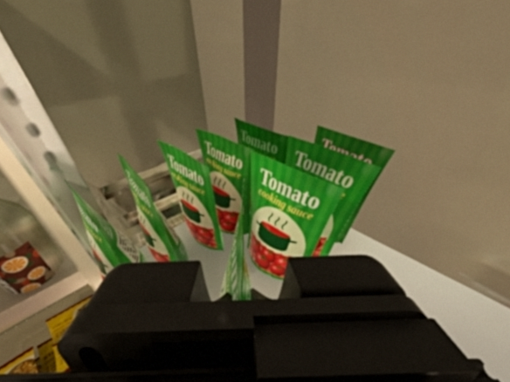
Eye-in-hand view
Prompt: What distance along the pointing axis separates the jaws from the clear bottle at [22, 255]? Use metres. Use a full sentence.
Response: Counting only the direction the gripper points, the clear bottle at [22, 255] is ahead of the jaw tips by 0.109 m.

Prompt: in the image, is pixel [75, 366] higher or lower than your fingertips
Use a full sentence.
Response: In the image, pixel [75, 366] appears lower than the fingertips.

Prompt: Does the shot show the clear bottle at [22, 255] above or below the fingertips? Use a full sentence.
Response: In the shot, the clear bottle at [22, 255] is above the fingertips.

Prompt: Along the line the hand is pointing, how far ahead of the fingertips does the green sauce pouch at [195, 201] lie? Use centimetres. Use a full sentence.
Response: Projected onto the approach axis, the distance from the fingertips to the green sauce pouch at [195, 201] comes to 15.7 cm.

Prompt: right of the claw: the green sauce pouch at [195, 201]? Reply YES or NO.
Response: NO.

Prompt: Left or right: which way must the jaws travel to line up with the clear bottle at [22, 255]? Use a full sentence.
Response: Compared with the jaws, the clear bottle at [22, 255] is off to the left.

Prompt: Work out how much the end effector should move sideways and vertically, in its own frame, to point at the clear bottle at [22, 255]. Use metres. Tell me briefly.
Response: Go 0.262 m left and 0.058 m down.

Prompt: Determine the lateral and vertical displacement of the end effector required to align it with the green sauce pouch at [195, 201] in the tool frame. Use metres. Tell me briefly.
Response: The gripper should go 0.056 m left and 0.011 m down.

